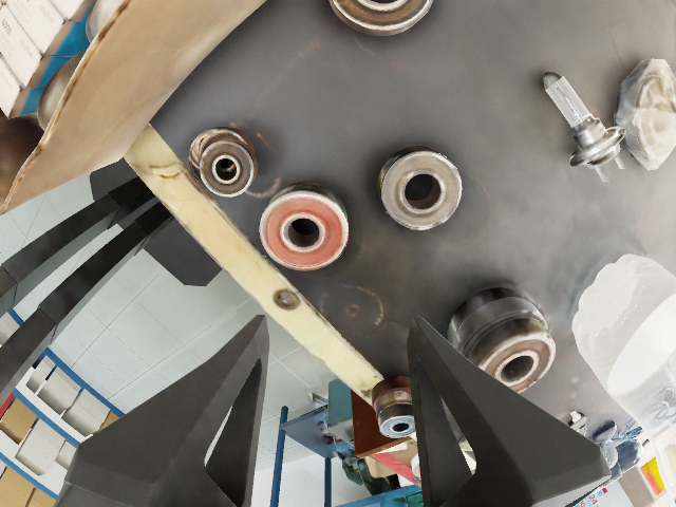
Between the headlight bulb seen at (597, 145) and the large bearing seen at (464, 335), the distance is 11.1 centimeters.
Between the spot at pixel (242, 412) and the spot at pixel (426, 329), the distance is 6.2 centimeters.
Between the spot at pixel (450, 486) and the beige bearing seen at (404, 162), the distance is 11.5 centimeters.
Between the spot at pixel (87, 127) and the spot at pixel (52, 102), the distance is 3.4 centimeters.
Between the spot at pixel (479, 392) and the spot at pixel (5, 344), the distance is 53.3 centimeters.
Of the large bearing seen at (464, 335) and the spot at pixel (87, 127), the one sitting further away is the large bearing seen at (464, 335).
